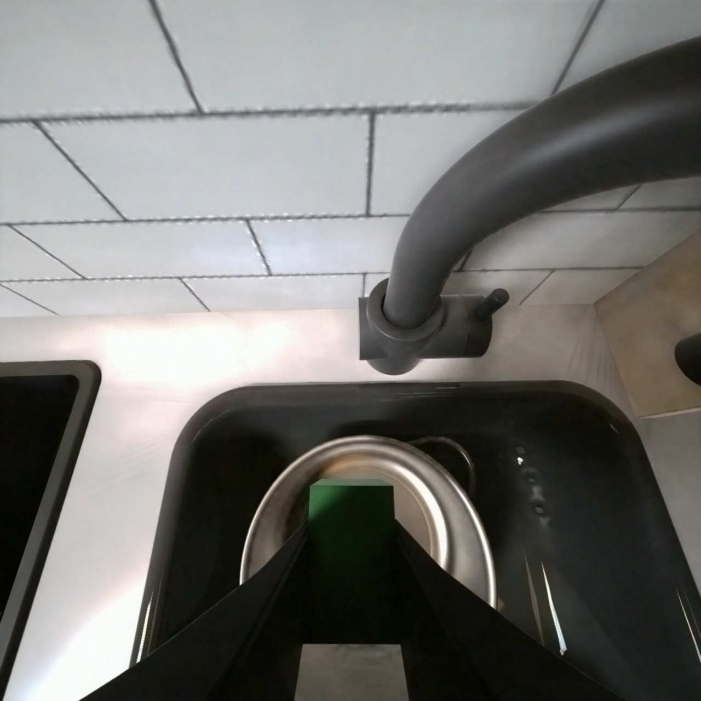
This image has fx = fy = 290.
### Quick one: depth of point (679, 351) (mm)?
That's 104 mm.

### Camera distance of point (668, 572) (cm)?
It's 12.6 cm away.

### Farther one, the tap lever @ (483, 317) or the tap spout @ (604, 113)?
It would be the tap lever.

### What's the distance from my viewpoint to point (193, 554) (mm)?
Around 144 mm.

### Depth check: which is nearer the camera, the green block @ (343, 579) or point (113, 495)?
Looks like the green block @ (343, 579).

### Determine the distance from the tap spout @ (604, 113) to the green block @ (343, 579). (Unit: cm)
I'd say 11.8 cm.

